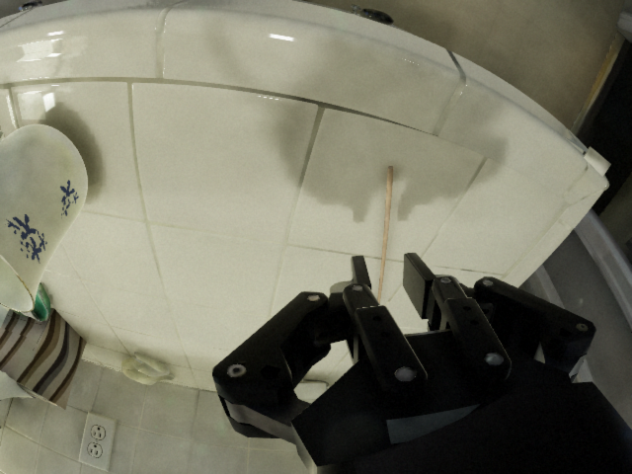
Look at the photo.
What's the depth to the crumpled sheet @ column 138, row 368? Report lengths in centimetres. Number only.
Answer: 40.3
Need depth of the wooden stick @ column 388, row 191 from the camera. Report lengths in centimetres. Number only.
Answer: 18.7
Give me the depth of the spot at pixel column 93, row 451. Report lengths in centimetres. Number only.
Answer: 36.1
Work out how far the spot at pixel column 180, row 119 is from the camera's viewpoint. Report lengths in centimetres. Number only.
Answer: 15.2
Who is nearer to the camera, the spot at pixel column 576, row 204 or the spot at pixel column 68, row 35?
Answer: spot at pixel column 68, row 35
How much depth separates the spot at pixel column 5, row 253 from the spot at pixel column 40, row 288? Report lengths in centimetres. Number only.
Answer: 18.2
Distance of the spot at pixel column 0, row 197 from the lens? Report lengths in centimetres. Number only.
Answer: 9.0
Distance, the wooden stick @ column 388, row 191 to the crumpled sheet @ column 138, row 368? Report lengths in centimetres. Number only.
Answer: 46.9
